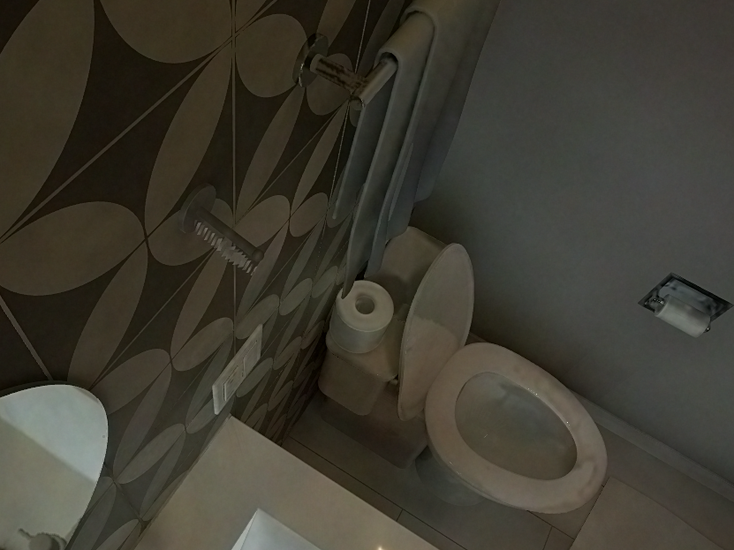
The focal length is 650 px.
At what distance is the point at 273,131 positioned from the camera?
0.59 metres

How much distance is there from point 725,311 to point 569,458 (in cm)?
51.2

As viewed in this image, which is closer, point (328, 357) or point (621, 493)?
point (328, 357)

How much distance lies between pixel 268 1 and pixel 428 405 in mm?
1269

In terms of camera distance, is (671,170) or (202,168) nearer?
(202,168)

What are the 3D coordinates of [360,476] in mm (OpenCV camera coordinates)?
(-19, 591, 1909)

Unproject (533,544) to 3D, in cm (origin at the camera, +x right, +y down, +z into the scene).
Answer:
(47.7, 77.6, 189.6)

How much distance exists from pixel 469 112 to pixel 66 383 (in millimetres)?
1208

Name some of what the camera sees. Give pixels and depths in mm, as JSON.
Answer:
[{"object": "toilet roll", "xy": [368, 311], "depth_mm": 1345}, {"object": "grey towel", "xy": [413, 160], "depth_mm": 865}]

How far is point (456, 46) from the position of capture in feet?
2.32

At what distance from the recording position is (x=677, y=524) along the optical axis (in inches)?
78.47

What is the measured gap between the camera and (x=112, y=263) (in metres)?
0.45

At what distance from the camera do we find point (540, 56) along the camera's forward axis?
1305 mm

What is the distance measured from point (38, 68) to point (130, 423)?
0.44 m

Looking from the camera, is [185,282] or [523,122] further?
[523,122]

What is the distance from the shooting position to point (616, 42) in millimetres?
1212

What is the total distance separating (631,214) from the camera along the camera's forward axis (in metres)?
1.48

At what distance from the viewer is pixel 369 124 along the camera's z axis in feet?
2.25
